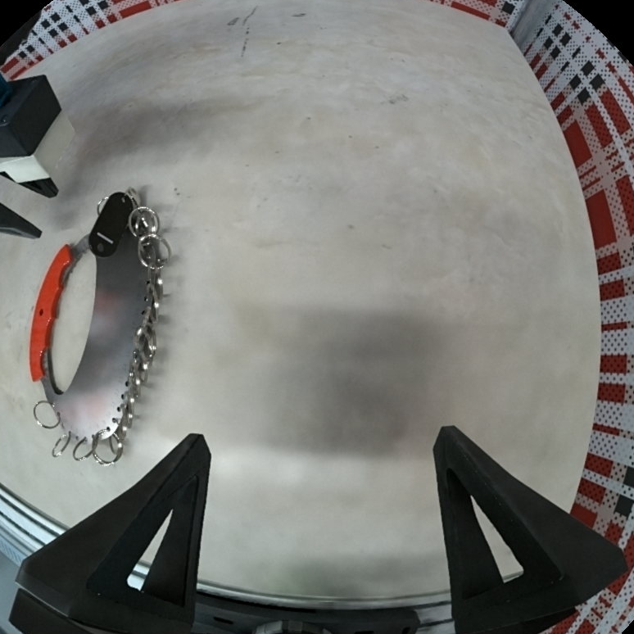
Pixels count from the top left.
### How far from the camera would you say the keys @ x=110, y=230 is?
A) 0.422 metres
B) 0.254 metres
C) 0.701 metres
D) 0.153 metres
D

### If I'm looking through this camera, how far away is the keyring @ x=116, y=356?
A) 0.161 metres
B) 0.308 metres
A

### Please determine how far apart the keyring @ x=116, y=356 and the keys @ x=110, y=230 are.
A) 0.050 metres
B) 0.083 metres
B

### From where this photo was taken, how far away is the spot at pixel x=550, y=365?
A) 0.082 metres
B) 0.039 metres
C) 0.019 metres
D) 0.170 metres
D

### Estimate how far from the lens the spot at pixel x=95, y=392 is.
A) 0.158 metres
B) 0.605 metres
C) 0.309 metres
A

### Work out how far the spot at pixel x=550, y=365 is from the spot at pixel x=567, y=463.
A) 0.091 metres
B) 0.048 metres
A

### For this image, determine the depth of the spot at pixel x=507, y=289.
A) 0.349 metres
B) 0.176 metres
B

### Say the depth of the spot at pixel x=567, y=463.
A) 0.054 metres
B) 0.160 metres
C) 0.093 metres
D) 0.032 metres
B

